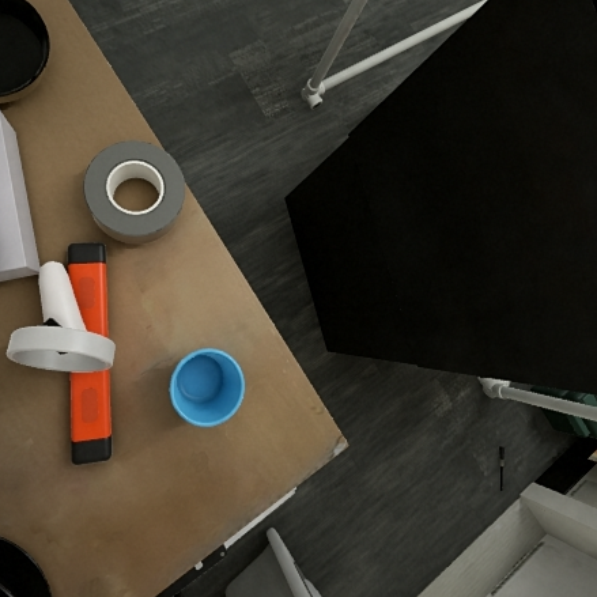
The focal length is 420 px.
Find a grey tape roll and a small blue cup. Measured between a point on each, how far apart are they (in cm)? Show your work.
Grey tape roll: pixel (106, 173), depth: about 46.7 cm
Small blue cup: pixel (201, 380), depth: about 49.8 cm
Offset in the image plane: about 26.1 cm
Depth offset = 49.8 - 46.7 = 3.1 cm
Distance = sqrt(offset in the image plane^2 + depth offset^2) = sqrt(26.1^2 + 3.1^2) = 26.3 cm
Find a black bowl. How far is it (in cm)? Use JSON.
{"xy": [7, 37], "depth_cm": 51.1}
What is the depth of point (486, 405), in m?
1.36
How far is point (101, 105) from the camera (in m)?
0.53
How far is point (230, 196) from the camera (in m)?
1.29
